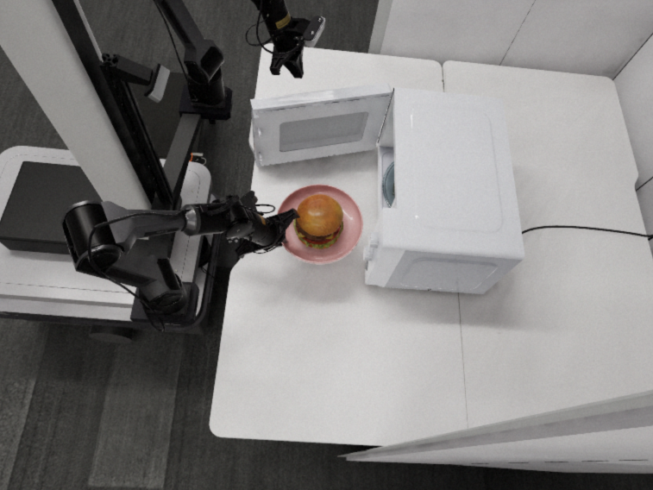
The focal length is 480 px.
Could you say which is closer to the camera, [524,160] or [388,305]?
[388,305]

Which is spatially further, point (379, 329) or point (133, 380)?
point (133, 380)

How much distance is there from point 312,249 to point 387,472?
1.046 m

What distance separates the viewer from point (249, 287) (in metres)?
1.221

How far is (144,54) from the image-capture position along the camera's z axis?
247.5 centimetres

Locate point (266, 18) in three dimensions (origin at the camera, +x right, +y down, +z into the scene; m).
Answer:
(-0.128, -0.481, 1.027)

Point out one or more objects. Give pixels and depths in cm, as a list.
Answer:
- burger [326,224]: 107.4 cm
- white microwave oven [446,239]: 103.8 cm

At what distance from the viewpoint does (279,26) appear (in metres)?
1.044

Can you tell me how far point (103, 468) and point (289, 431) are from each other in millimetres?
975

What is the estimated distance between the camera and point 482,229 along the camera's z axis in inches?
41.54

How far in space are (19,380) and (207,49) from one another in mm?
1397

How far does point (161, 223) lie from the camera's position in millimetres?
801

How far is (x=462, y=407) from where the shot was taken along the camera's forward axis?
3.752 feet

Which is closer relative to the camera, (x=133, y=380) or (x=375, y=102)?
(x=375, y=102)

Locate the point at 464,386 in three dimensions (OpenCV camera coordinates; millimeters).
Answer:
(333, 343, 1165)

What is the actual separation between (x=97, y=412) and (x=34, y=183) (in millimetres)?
857

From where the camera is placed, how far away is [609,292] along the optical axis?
1.305 metres

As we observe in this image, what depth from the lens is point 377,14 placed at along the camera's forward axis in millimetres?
1464
